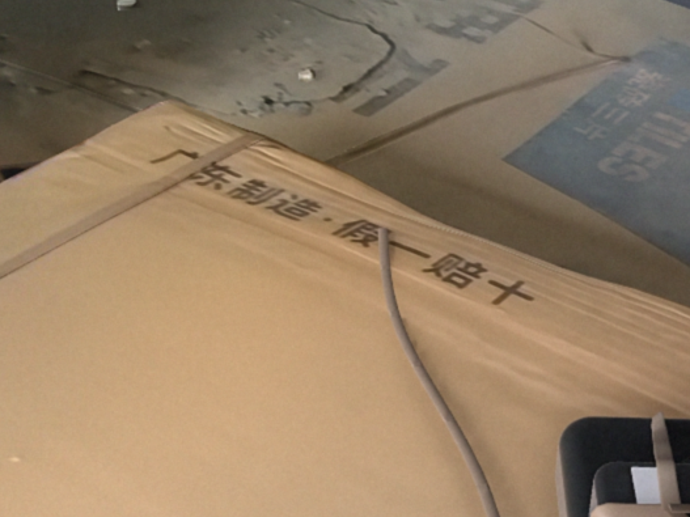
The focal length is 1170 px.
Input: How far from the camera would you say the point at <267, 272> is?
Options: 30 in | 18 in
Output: 18 in
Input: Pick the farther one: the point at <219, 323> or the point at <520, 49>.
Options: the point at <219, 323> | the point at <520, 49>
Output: the point at <520, 49>
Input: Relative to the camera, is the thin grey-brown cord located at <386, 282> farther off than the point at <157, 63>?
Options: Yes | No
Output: No
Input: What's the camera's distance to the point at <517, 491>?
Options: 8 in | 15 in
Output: 15 in
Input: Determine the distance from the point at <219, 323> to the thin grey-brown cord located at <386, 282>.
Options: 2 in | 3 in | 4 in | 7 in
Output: 3 in
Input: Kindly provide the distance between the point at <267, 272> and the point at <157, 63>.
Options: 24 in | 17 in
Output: 17 in
